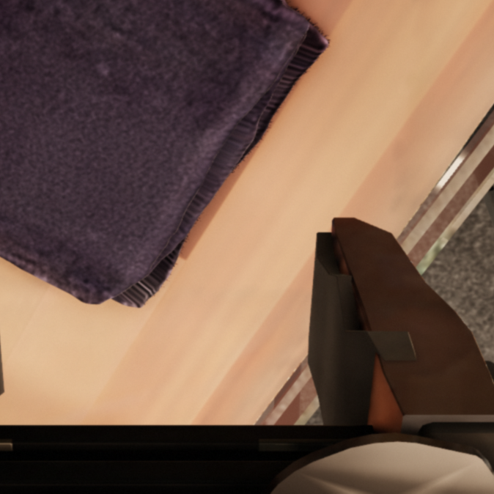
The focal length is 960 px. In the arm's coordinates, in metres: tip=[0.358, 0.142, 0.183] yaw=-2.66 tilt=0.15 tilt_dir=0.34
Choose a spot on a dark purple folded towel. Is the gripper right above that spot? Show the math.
Dark purple folded towel: at (148, 45)
Going straight down, the gripper lands at: (212, 86)
Gap right in the image ≈ -0.015 m
Gap up in the image ≈ 0.010 m
Image right, in the arm's axes = (cos(yaw), sin(yaw)) = (cos(-2.66), sin(-2.66)) = (-0.886, -0.463)
Image up, in the arm's axes = (-sin(yaw), cos(yaw)) = (0.463, -0.886)
Move = gap right · image right + gap up · image up = -0.015 · (-0.886, -0.463) + 0.010 · (0.463, -0.886) = (0.018, -0.002) m
Goal = tip + move = (0.358, 0.142) + (0.018, -0.002) = (0.376, 0.140) m
Distance to move = √(0.018² + (-0.002)²) = 0.018 m
Lined up (within 0.02 m)? 0.018 < 0.02, so yes
